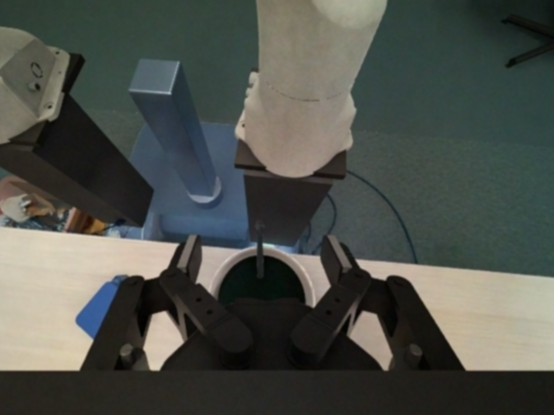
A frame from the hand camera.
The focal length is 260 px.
more distant: the black spoon at [261, 232] or the point at [390, 20] ... The point at [390, 20]
more distant: the point at [42, 142] or the point at [120, 43] ... The point at [120, 43]
more distant: the point at [179, 156] or the point at [404, 133] ... The point at [404, 133]
